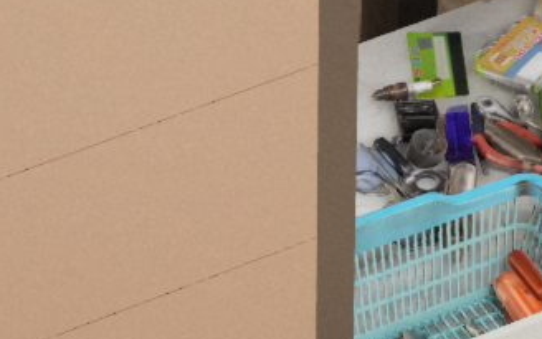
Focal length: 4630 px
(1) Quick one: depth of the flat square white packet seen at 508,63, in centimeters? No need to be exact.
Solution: I'd say 427 centimeters.
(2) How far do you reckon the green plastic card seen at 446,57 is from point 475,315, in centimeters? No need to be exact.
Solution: They're about 35 centimeters apart.
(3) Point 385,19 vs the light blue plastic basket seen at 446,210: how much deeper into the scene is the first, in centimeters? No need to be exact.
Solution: The gap is 71 centimeters.
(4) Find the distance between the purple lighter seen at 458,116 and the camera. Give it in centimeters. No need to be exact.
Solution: It's about 423 centimeters away.
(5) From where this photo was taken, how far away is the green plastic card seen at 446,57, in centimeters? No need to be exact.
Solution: Maybe 430 centimeters.
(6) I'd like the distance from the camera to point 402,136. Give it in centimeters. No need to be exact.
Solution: Maybe 422 centimeters.
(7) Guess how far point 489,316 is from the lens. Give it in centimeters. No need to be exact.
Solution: Its depth is about 404 centimeters.
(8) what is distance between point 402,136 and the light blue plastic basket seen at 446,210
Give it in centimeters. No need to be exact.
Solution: Estimated: 23 centimeters.
